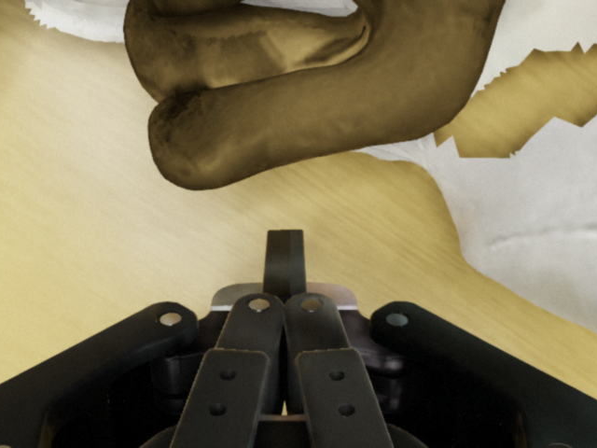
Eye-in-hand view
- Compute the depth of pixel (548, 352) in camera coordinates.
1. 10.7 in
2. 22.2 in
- 1
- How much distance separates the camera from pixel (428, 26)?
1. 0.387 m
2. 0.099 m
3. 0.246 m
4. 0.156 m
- 4
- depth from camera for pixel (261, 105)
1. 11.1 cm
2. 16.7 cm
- 2
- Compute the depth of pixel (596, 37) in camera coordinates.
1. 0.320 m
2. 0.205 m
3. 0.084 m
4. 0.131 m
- 2
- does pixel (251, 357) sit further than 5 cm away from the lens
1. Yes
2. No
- 1
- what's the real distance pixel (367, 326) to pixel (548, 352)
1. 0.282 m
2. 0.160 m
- 2
